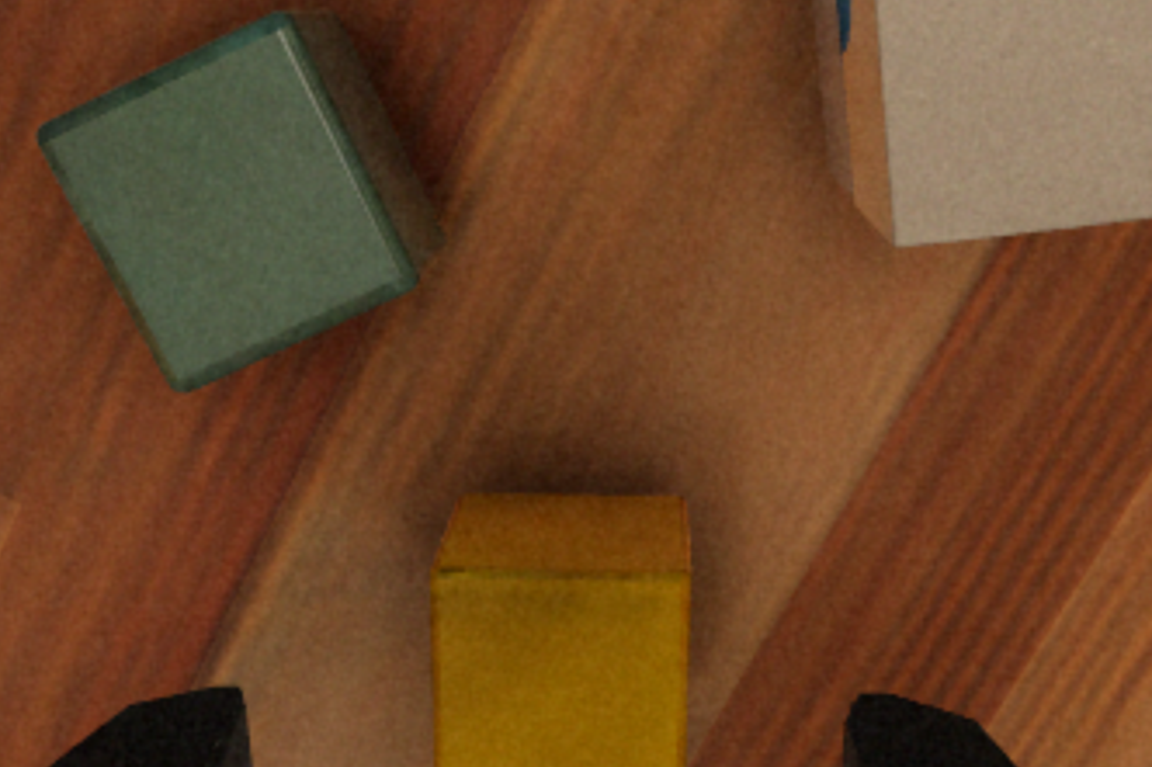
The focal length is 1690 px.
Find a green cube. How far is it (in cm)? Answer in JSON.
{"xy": [258, 154], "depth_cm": 16.8}
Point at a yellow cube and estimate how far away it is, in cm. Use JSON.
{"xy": [543, 619], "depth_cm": 18.1}
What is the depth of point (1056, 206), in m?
0.140
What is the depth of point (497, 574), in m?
0.179
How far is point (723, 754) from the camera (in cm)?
21.8
